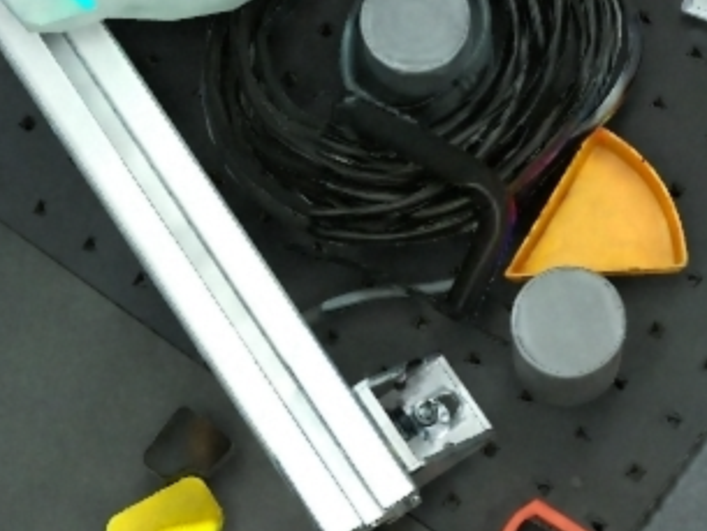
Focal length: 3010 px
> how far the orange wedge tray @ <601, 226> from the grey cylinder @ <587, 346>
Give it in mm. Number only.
82
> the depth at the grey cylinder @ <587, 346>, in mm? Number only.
1120
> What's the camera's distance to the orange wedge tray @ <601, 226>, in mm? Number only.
1187
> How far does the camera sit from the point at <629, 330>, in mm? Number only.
1184
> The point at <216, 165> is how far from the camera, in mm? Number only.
1208
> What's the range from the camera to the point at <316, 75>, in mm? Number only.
1214
